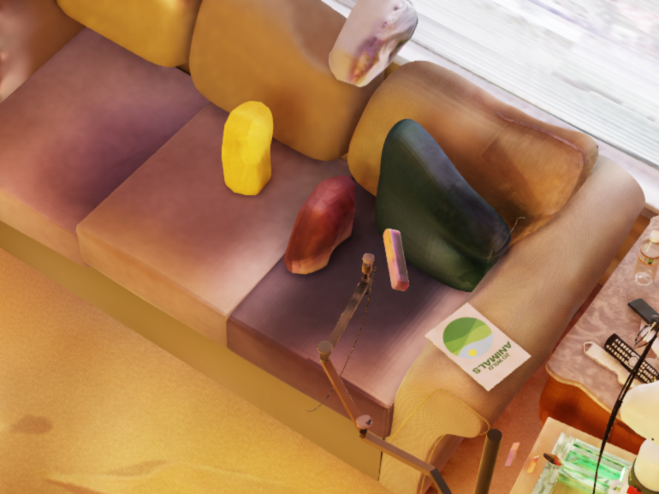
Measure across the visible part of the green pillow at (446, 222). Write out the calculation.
True span ≈ 41.1 cm
Edges: (380, 163), (494, 264)
Apparent span = √((494 − 380)² + (264 − 163)²) = 152 px
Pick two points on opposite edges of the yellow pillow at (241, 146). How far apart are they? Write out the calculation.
True span ≈ 13.5 cm
Edges: (221, 146), (269, 148)
Apparent span = √((269 − 221)² + (148 − 146)²) = 48 px
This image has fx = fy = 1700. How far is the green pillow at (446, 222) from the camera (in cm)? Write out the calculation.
Depth = focal length × true span ÷ apparent span = 1700 × 41.1 ÷ 152 = 459.7 cm
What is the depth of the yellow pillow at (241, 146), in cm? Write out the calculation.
Depth = focal length × true span ÷ apparent span = 1700 × 13.5 ÷ 48 = 478.1 cm
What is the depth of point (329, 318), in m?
4.64
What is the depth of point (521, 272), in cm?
449.7
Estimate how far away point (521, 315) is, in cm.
439.8
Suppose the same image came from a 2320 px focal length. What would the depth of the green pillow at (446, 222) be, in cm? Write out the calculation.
Depth = focal length × true span ÷ apparent span = 2320 × 41.1 ÷ 152 = 627.3 cm
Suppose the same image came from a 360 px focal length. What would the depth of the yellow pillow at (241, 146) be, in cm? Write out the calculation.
Depth = focal length × true span ÷ apparent span = 360 × 13.5 ÷ 48 = 101.2 cm
